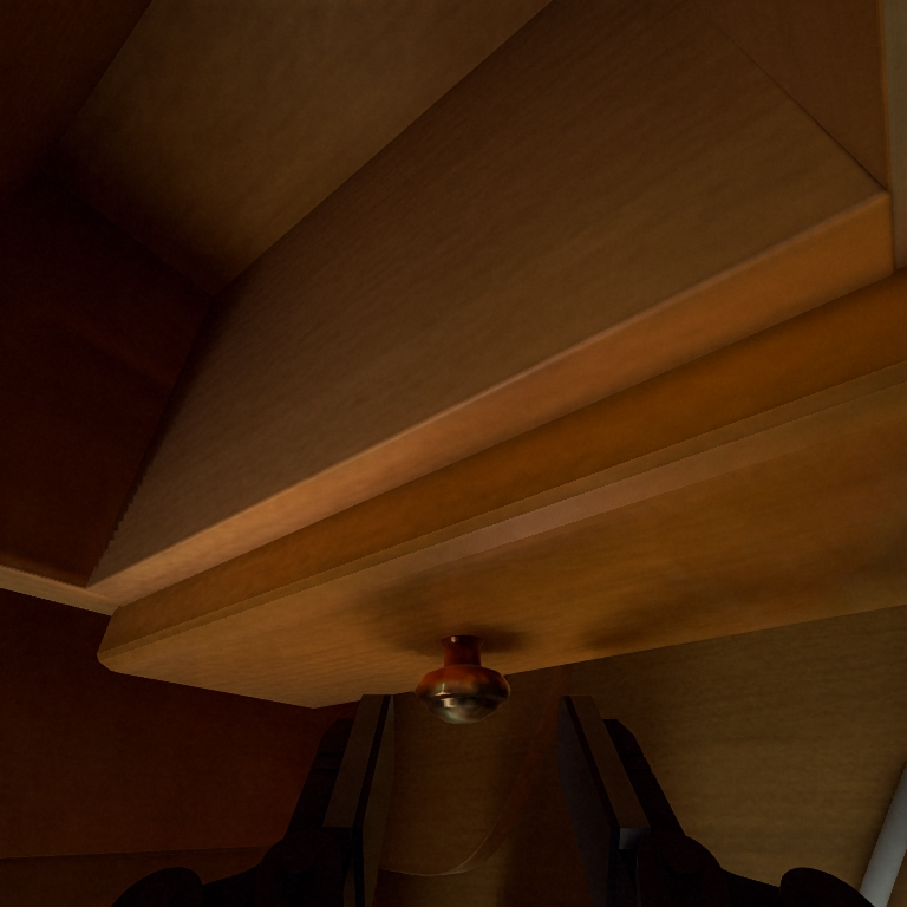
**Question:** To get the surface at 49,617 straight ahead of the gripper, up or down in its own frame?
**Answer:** Down

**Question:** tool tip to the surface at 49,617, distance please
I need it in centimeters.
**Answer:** 21.8 cm

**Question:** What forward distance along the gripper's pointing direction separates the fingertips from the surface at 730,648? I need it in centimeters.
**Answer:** 13.5 cm

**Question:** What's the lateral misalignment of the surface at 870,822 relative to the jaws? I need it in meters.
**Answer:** Right by 0.161 m

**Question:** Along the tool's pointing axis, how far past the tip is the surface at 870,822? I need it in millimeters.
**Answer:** 72 mm

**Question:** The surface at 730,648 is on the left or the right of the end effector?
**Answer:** Right

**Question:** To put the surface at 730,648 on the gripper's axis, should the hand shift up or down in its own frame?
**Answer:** Down

